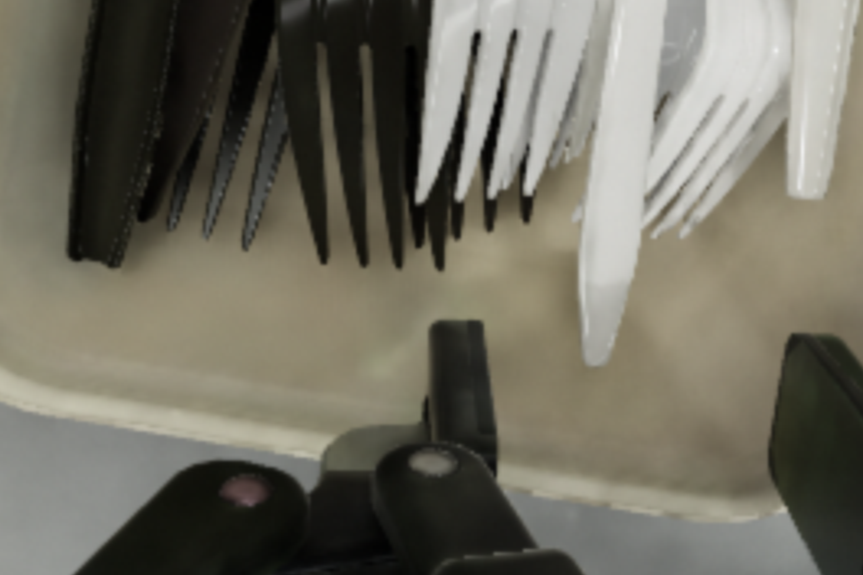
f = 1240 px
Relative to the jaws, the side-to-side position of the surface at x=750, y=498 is 0.9 inches to the right.
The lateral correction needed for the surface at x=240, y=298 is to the left.
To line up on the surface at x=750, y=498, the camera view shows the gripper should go down.
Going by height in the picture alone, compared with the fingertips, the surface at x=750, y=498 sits lower.
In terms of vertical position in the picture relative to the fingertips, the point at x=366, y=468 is further down.
